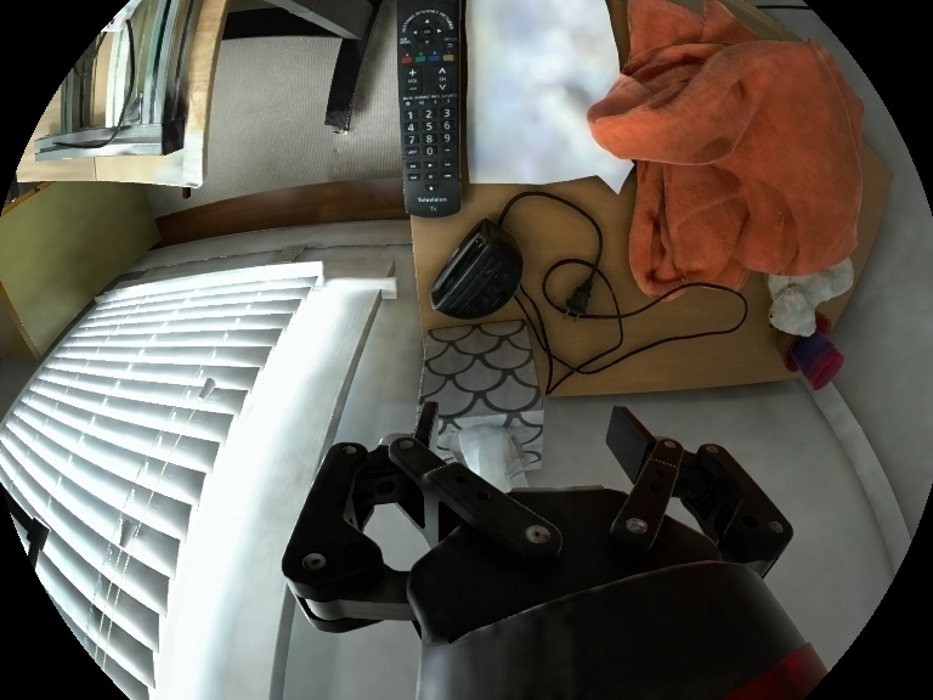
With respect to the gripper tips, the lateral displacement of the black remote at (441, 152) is 0.05 m to the left.
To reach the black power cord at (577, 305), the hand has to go right.
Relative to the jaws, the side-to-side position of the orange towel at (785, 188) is 0.24 m to the right.
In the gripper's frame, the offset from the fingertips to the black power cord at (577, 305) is 0.09 m to the right, 0.03 m up and 0.19 m forward.
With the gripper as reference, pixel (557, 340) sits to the right.
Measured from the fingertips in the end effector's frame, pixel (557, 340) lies 0.08 m to the right, 0.02 m down and 0.23 m forward.
